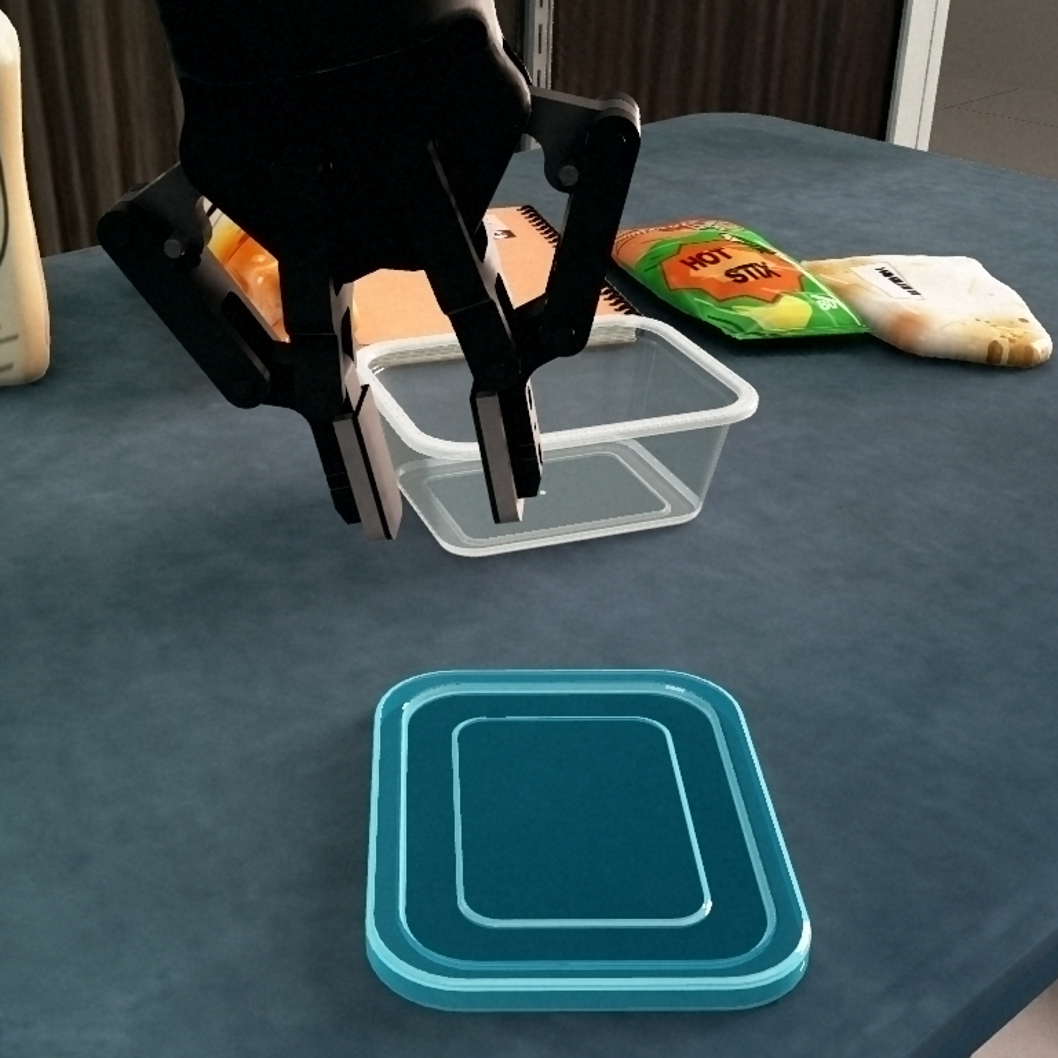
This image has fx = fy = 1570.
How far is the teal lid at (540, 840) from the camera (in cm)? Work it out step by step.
True span ≈ 11.7 cm
Edges: (369, 840), (783, 840)
Span in pixels = 783 - 369 = 414 px
Depth = focal length · true span / span in pixels = 1570 · 11.7 / 414 = 44.4 cm
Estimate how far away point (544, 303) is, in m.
0.387
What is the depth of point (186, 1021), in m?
0.396
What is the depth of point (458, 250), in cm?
36.6
